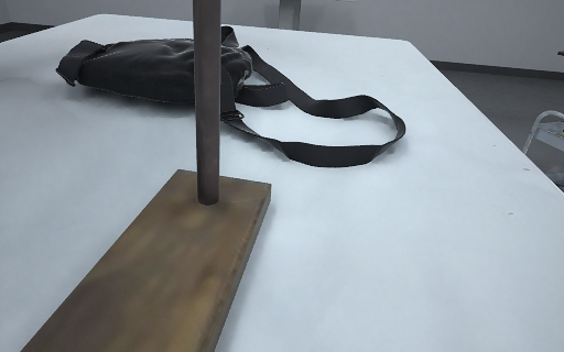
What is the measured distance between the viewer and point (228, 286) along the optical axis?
0.212 metres

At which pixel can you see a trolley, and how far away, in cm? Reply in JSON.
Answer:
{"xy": [544, 134], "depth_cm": 154.8}

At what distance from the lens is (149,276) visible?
0.215m

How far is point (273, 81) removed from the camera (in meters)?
0.574

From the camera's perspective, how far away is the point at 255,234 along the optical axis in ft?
0.868

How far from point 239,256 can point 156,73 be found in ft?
0.973

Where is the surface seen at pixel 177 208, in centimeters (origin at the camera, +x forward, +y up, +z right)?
(27.1, -2.3, -7.3)

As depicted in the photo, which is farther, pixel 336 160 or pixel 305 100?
pixel 305 100

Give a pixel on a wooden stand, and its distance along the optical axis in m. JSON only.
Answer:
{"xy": [156, 261], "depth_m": 0.225}

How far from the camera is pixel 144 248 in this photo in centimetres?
23.4

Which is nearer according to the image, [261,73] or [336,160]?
[336,160]

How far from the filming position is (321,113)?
0.485 m

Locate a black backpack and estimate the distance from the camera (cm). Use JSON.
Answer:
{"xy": [118, 68], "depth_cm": 45.8}

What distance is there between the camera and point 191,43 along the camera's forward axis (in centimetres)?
53.6

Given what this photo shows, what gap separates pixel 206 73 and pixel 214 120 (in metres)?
0.031

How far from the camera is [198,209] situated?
272 millimetres

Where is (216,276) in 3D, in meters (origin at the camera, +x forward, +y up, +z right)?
(0.218, -0.057, -0.037)

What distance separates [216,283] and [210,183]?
7.8 centimetres

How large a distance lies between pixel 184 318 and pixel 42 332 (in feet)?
0.211

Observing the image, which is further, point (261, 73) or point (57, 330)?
point (261, 73)
